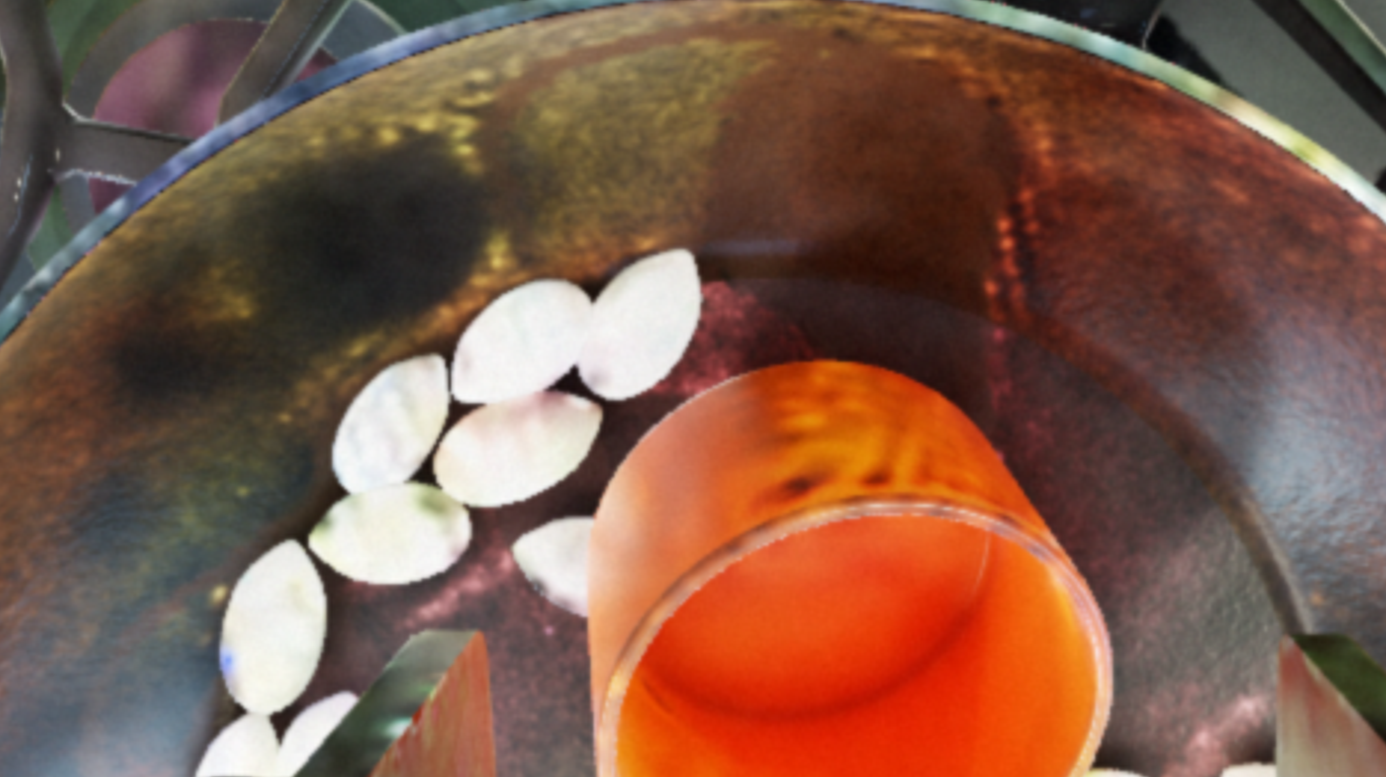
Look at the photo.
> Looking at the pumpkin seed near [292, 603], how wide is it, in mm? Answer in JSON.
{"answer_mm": 12}
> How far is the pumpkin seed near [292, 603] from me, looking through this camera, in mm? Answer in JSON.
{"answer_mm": 200}
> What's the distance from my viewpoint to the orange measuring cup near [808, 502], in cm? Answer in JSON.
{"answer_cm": 15.3}
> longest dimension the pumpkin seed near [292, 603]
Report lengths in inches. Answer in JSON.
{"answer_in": 0.8}
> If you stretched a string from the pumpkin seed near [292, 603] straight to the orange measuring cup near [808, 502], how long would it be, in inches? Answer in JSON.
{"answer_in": 3.2}
